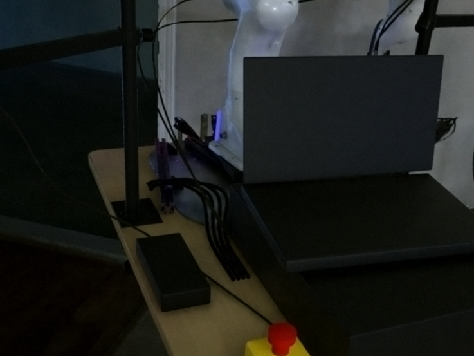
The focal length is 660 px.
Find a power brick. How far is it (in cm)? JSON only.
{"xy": [168, 257], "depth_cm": 108.8}
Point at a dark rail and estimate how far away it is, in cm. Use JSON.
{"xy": [163, 159], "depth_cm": 145.9}
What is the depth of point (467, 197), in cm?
229.5
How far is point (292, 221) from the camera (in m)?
1.029
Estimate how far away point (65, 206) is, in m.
3.207
